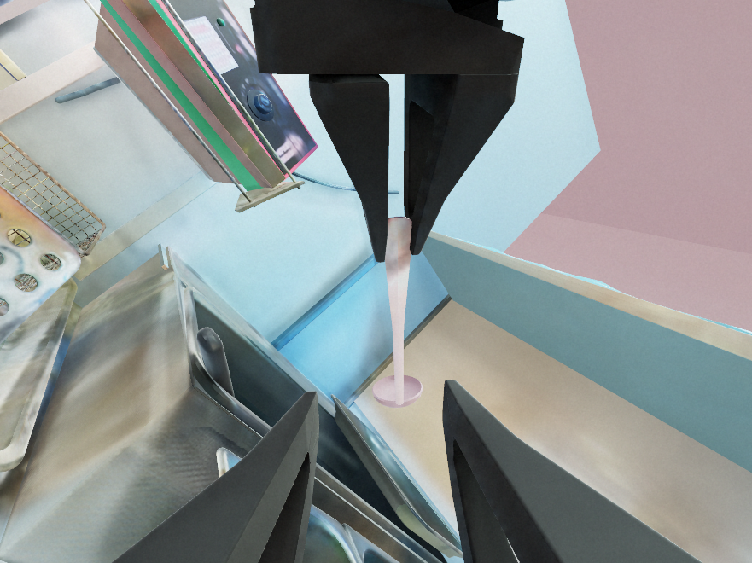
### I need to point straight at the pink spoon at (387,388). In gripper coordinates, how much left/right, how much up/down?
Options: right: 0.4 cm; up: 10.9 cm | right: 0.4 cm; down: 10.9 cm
right: 0.4 cm; down: 10.9 cm

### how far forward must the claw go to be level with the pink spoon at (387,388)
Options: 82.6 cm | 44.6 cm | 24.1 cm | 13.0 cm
13.0 cm

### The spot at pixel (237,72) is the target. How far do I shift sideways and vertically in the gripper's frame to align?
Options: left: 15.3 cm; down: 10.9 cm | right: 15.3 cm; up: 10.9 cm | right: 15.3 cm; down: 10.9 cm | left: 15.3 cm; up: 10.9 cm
left: 15.3 cm; up: 10.9 cm

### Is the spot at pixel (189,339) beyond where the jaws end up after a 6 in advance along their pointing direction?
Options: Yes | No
Yes

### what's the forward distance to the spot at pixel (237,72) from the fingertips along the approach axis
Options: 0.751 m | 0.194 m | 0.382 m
0.382 m

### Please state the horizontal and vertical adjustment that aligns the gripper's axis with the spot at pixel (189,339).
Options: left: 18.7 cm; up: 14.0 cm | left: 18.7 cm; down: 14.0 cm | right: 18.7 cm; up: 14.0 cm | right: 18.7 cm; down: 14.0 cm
left: 18.7 cm; down: 14.0 cm

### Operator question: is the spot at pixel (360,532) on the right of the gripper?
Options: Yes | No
No

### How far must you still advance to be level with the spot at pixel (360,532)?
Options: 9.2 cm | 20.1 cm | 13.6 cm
20.1 cm

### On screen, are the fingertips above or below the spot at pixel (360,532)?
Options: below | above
above

